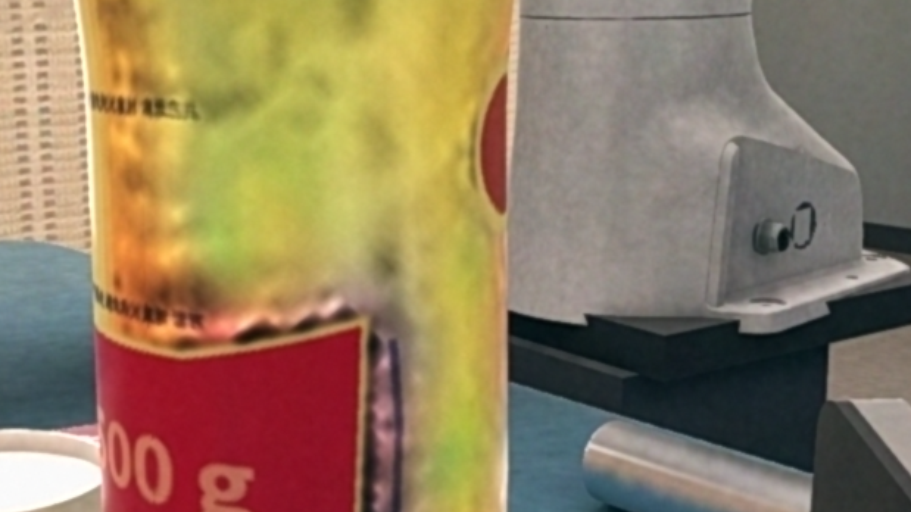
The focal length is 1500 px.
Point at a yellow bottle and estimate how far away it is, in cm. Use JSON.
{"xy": [270, 72], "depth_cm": 18.2}
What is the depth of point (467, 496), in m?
0.20
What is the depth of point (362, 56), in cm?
18.2
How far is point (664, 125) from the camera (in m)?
0.68
